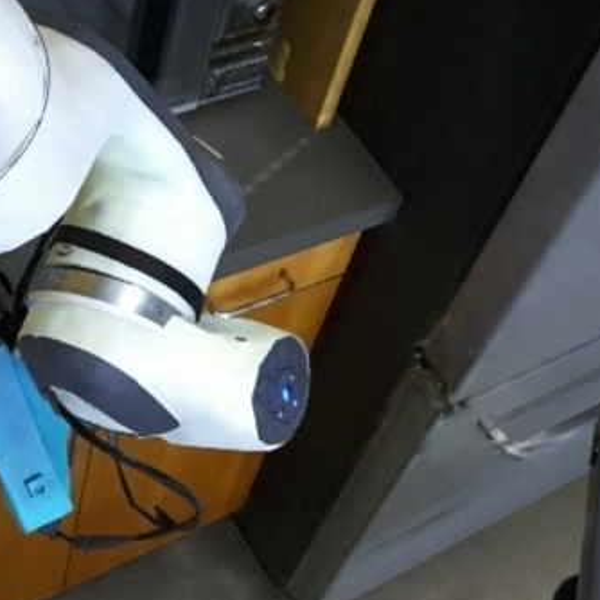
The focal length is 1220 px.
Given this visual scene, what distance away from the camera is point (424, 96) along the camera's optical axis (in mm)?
1217

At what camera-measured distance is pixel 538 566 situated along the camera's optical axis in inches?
80.96

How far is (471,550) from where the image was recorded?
2045 millimetres

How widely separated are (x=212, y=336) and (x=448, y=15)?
0.544m

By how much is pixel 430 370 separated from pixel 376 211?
19.6 cm

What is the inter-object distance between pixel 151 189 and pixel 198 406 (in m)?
0.131

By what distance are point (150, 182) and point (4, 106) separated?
0.247 metres

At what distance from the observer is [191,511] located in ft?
5.759

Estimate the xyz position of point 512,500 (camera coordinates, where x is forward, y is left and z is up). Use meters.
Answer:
(1.961, -0.347, -0.326)

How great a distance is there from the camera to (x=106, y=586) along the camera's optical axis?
73.10 inches

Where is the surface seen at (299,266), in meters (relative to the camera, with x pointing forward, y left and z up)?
(1.338, 0.001, 0.036)

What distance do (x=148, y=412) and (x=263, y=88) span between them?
2.208 ft

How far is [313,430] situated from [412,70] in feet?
1.905

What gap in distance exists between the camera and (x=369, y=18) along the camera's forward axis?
1.255 meters

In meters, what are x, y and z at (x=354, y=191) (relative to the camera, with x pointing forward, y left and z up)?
(1.276, -0.057, 0.112)

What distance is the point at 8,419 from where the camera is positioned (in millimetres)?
814

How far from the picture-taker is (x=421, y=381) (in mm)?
1380

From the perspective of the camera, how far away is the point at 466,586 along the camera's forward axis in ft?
6.564
